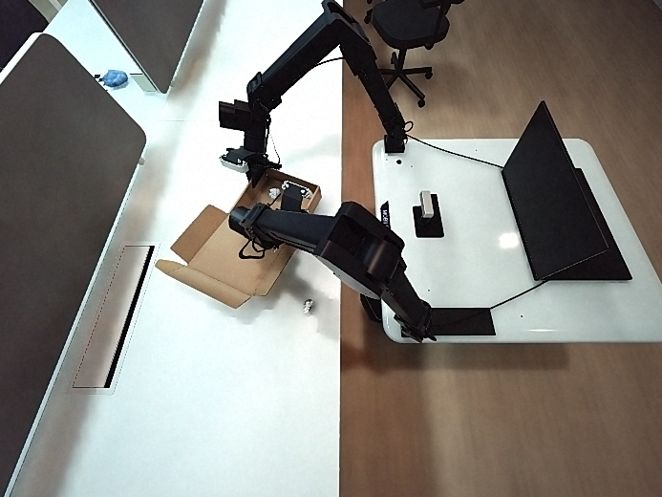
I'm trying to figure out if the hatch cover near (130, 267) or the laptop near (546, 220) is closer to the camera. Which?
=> the laptop
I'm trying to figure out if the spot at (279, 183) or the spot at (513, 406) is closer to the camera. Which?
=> the spot at (279, 183)
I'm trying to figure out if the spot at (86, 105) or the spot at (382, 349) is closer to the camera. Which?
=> the spot at (86, 105)
